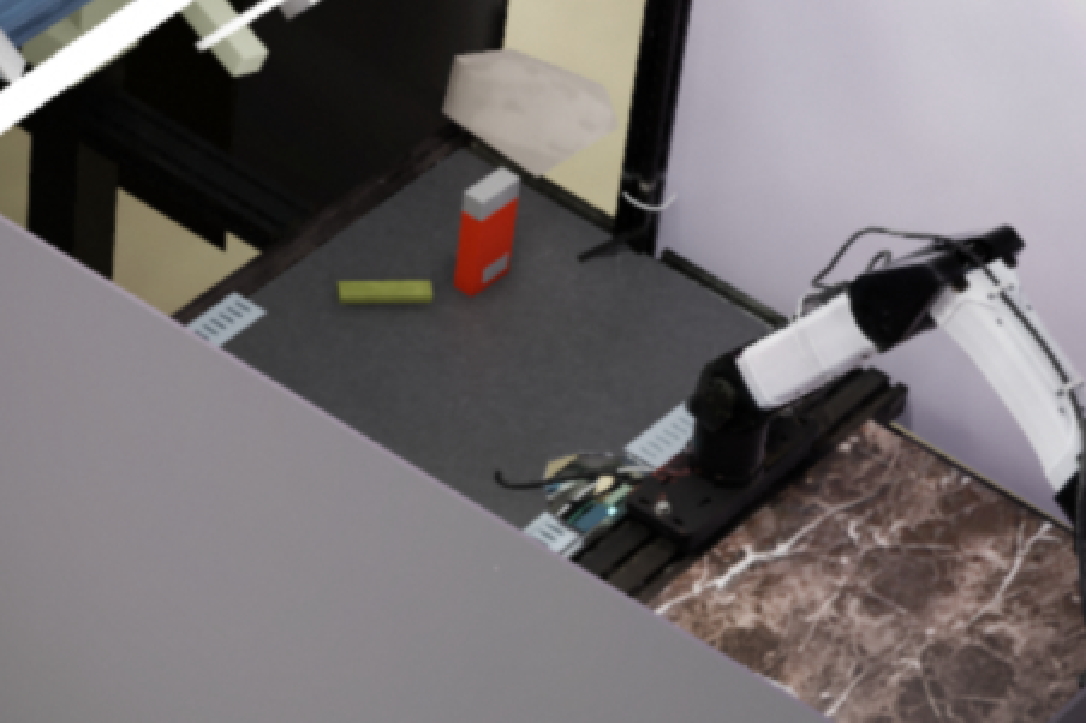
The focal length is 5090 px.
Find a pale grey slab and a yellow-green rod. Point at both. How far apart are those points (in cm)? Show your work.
Pale grey slab: pixel (508, 109), depth ~ 467.2 cm
Yellow-green rod: pixel (376, 291), depth ~ 452.7 cm
Offset in the image plane ~ 20.3 cm
Depth offset = 467.2 - 452.7 = 14.5 cm
Distance = sqrt(offset in the image plane**2 + depth offset**2) = sqrt(20.3**2 + 14.5**2) = 24.9 cm
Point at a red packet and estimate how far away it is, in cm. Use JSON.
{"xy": [484, 263], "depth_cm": 453.7}
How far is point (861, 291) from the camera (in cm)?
406.4
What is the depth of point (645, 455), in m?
4.410
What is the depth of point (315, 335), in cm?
449.3
